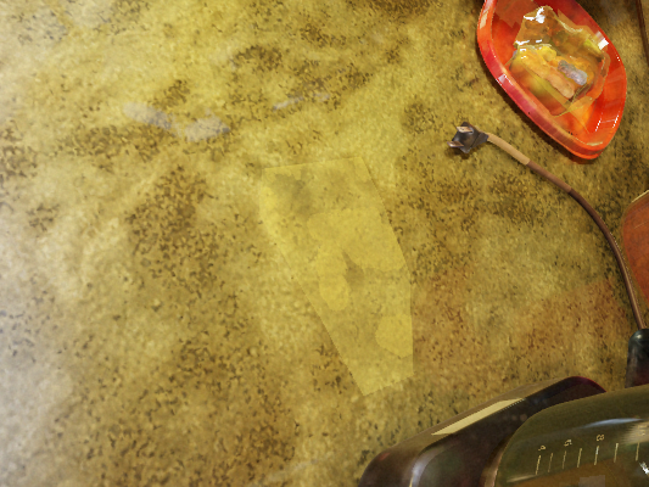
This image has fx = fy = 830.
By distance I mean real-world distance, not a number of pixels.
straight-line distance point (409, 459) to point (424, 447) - 1.1cm
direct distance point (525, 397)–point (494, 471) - 6.1cm
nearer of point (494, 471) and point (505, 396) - point (494, 471)
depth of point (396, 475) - 42.8cm
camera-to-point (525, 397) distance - 48.8cm
